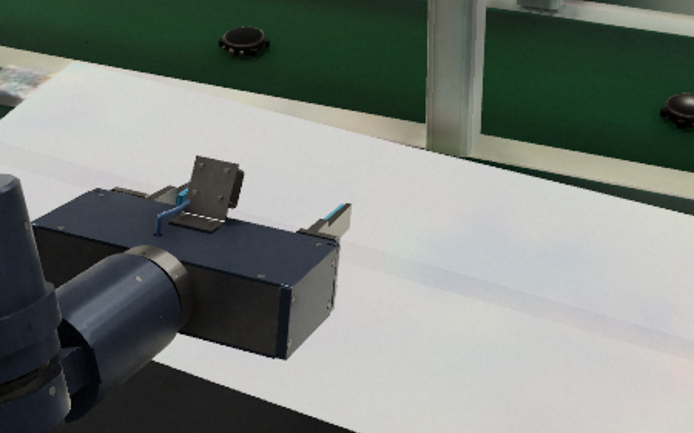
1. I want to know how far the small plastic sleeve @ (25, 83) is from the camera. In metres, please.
1.30 m
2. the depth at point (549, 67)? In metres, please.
1.32 m
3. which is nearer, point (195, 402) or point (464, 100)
point (464, 100)
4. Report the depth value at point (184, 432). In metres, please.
1.80 m
